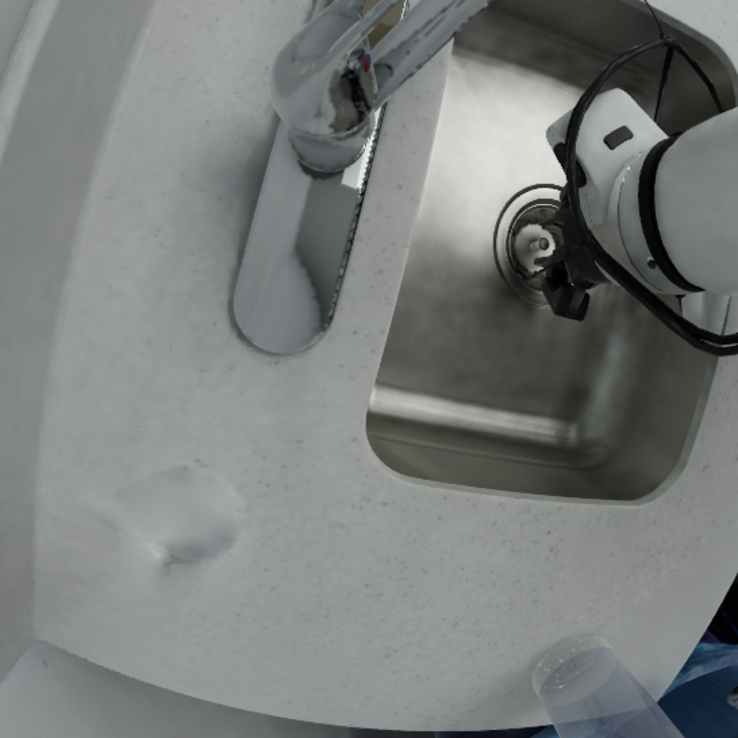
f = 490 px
Q1. Depth to the point at column 108, row 122, please. Use meters.
A1. 0.242 m.

Q2. Which of these is closer to the viewer: the faucet spout located at column 439, row 22 or the faucet base plate located at column 318, row 243?
A2. The faucet spout.

Q3. Work out how far the clear bottle located at column 579, row 699 is from the camera's viewpoint. Use meters.
A3. 0.295 m.

Q4. Which one is deeper in the image, the point at column 362, row 635 or the faucet handle located at column 339, row 115?
A4. The point at column 362, row 635.

Q5. For this image, determine the depth of the point at column 41, row 235. Use meters.
A5. 0.215 m.

